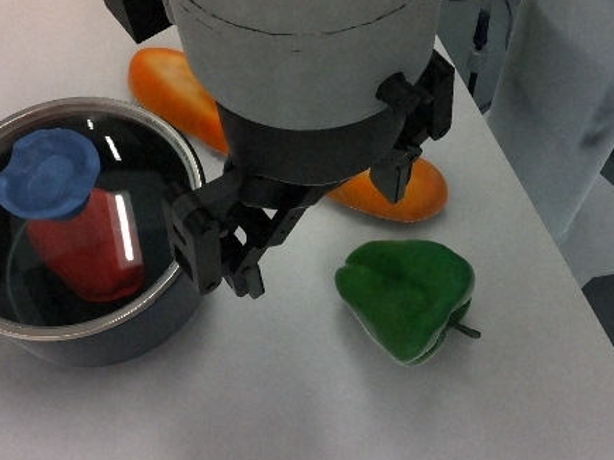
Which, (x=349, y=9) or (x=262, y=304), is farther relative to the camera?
(x=262, y=304)

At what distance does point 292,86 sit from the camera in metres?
0.227

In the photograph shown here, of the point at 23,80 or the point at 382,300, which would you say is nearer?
the point at 382,300

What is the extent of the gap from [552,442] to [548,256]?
0.135 m

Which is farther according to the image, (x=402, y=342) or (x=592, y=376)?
(x=592, y=376)

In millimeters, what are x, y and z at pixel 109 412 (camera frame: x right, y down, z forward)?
(-132, 122, 516)

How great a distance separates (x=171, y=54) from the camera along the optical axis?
24.37 inches

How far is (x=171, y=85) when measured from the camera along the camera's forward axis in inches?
23.68

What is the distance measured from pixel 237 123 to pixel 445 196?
1.038 feet

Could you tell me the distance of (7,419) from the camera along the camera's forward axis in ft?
1.692

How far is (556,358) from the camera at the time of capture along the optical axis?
52.3 cm

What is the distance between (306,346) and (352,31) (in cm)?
35.1

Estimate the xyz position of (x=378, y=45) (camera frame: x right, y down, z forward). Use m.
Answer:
(0.020, -0.053, 0.218)

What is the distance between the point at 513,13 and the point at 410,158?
1.390m

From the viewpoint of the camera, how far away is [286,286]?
21.79 inches

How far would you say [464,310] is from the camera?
1.650 ft

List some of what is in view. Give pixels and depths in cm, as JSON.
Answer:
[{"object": "black pot", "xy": [92, 350], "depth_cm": 48.5}, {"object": "green bell pepper", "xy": [423, 291], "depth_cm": 47.1}]

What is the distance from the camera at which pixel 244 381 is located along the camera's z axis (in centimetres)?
52.2
